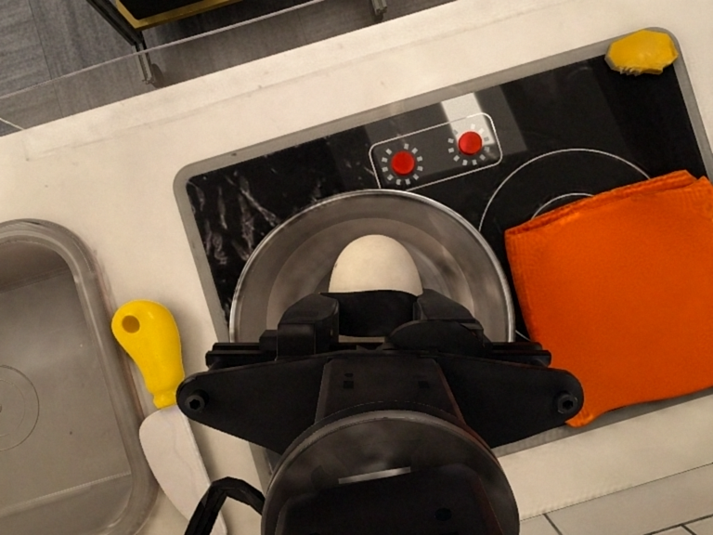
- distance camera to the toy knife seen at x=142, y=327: 0.225 m.
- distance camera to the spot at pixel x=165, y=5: 0.784 m.
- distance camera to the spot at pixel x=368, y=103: 0.245 m.
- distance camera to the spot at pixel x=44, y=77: 0.892 m.
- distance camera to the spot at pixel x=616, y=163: 0.240 m.
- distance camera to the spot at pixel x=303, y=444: 0.067 m.
